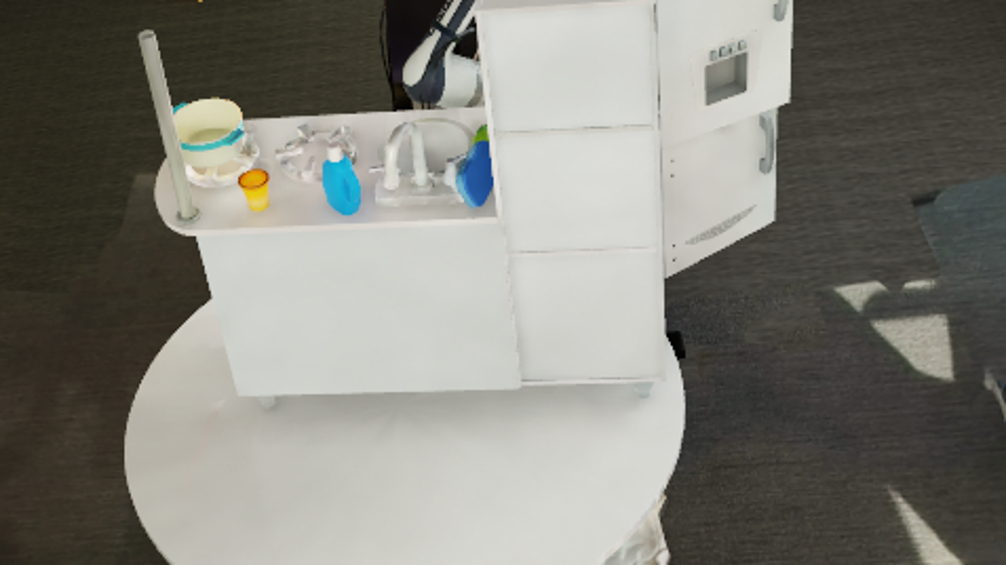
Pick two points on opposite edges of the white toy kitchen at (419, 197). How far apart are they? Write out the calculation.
Actual size ≈ 104.6 cm
Endpoints: (202, 260), (788, 92)
Size in the image = √((788 − 202)² + (260 − 92)²) = 610 px
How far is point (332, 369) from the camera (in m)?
2.98
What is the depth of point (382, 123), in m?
2.95
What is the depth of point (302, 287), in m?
2.86
